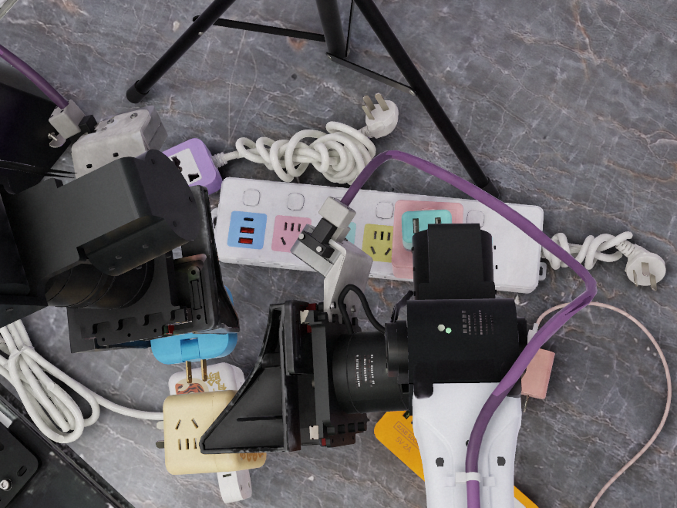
### I need to know: is the purple power strip at pixel (203, 172) over 0.4 m from the camera? True or false?
true

### From the camera's point of view, is the coiled white cable at pixel (37, 388) more than 2.3 m away? True or false?
false

### How far off is the purple power strip at pixel (203, 172) from the coiled white cable at pixel (37, 388), in m? Number only.
0.250

